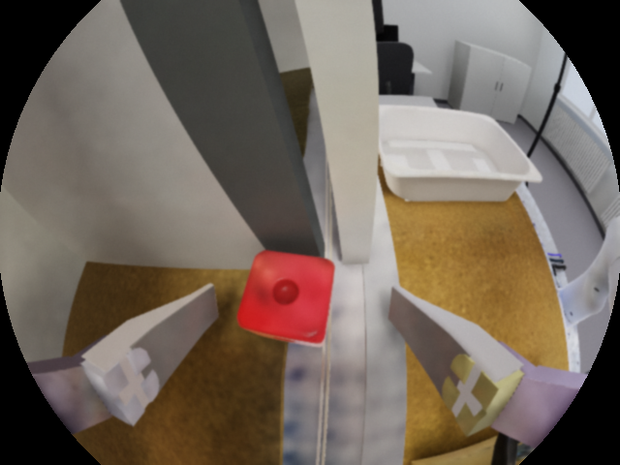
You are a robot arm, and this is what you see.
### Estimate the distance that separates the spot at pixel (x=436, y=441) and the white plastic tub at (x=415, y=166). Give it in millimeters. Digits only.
578

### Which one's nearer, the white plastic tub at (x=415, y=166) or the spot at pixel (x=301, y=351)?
spot at pixel (x=301, y=351)

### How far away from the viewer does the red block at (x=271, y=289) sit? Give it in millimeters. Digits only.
83

